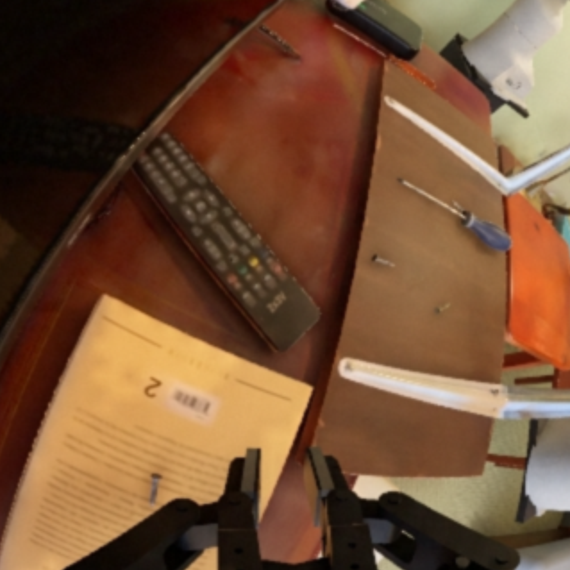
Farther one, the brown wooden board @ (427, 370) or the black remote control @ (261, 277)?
The brown wooden board
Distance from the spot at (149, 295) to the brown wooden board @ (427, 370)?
0.26 meters
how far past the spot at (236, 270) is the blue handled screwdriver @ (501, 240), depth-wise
0.10 meters
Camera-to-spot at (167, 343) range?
0.20 meters
